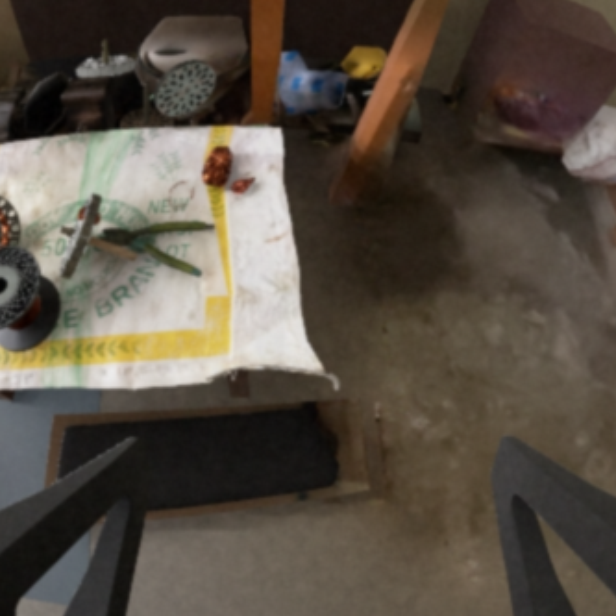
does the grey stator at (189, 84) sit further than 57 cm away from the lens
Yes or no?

yes

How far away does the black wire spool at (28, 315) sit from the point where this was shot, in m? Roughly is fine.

0.58 m, roughly.

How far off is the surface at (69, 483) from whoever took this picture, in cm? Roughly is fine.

About 8 cm.

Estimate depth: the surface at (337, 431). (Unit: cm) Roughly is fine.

About 81 cm from the camera.

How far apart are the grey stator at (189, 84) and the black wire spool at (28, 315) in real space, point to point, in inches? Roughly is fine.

Roughly 22 in.

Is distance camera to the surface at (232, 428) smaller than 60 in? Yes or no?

yes

